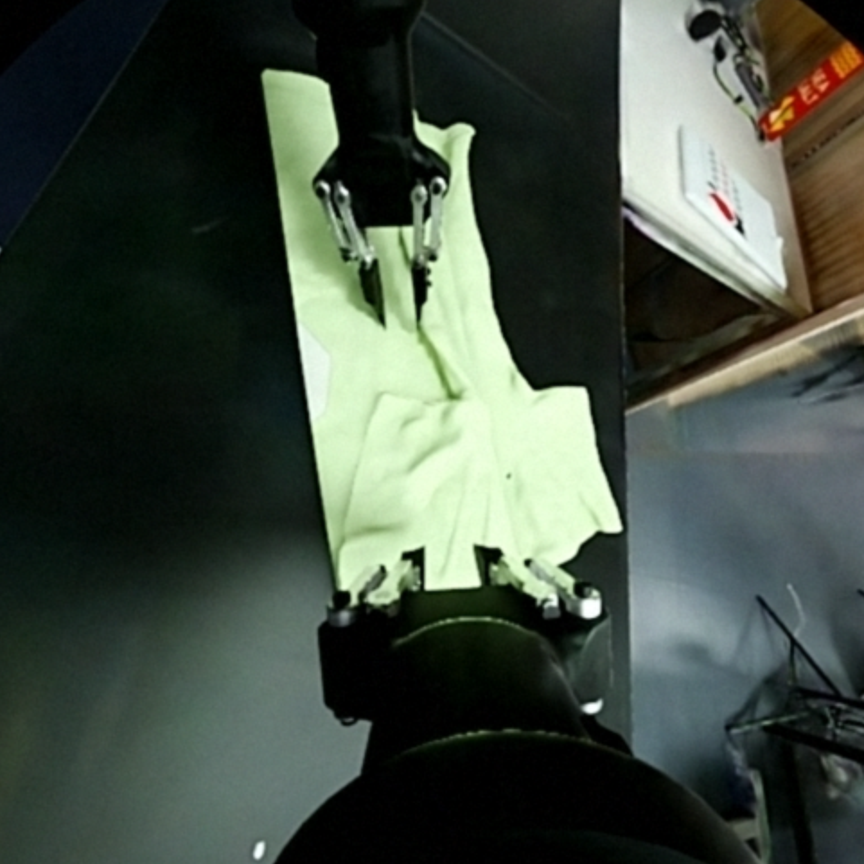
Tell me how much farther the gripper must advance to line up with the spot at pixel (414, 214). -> 3.3 cm
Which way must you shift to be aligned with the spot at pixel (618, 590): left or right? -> right
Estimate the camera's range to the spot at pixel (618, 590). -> 39.9 cm
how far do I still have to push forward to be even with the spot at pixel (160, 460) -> 2.7 cm
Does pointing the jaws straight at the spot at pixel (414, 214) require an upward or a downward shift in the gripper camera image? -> up
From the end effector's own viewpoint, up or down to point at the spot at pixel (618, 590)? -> down
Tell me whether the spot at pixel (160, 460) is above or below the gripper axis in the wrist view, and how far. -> up 5.4 cm
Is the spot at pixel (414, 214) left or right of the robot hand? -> left
